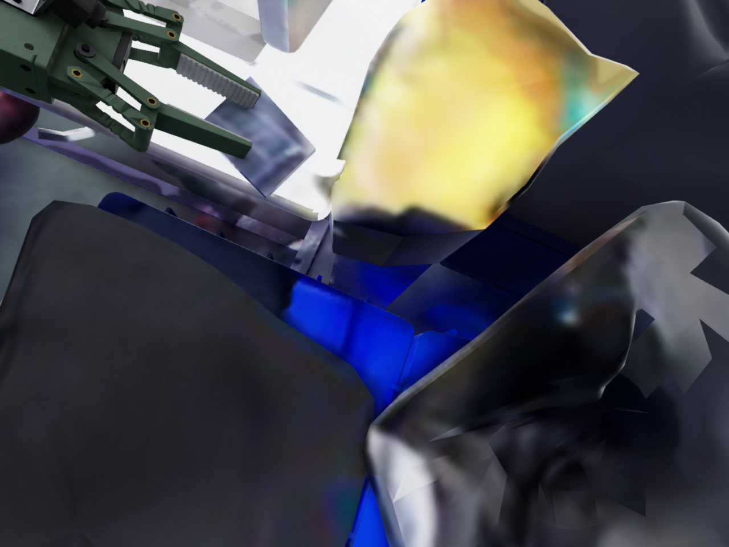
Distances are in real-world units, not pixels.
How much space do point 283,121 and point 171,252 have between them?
0.810 ft

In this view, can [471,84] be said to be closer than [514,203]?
Yes

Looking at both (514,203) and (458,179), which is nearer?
(458,179)

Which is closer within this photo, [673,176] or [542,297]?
[542,297]

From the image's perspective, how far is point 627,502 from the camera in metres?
0.394

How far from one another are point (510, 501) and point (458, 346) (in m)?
0.199

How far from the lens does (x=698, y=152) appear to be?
2.701 feet

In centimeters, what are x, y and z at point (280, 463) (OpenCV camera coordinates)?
(-10.2, 23.0, 41.5)

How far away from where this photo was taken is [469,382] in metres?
0.440

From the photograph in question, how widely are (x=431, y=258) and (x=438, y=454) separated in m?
0.239

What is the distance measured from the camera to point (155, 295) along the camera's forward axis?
0.433m

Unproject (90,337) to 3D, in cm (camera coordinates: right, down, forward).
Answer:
(-32.4, 7.6, 40.5)

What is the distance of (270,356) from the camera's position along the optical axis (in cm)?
44.6

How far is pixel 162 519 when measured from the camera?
1.216 ft

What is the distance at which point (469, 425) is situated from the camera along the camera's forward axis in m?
0.420

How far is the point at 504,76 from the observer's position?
1.269 ft

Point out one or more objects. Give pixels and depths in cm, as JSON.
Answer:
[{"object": "yellow sack", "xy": [463, 68], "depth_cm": 38.7}]

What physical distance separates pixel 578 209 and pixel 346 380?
62.2 cm
